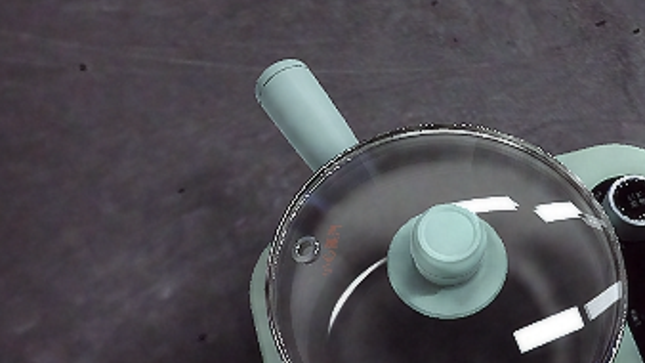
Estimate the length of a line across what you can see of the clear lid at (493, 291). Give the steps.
Physical span ≈ 15.5 cm
Edges: (265, 291), (625, 291)
Span in the image = 625 - 265 = 360 px
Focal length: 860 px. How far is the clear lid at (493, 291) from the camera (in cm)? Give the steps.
Depth = focal length × physical span / span in the image = 860 × 15.5 / 360 = 37.0 cm
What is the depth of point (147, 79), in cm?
59.2
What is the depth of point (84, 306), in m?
0.519
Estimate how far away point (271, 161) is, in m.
0.566
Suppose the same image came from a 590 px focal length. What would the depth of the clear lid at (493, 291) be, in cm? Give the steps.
Depth = focal length × physical span / span in the image = 590 × 15.5 / 360 = 25.4 cm
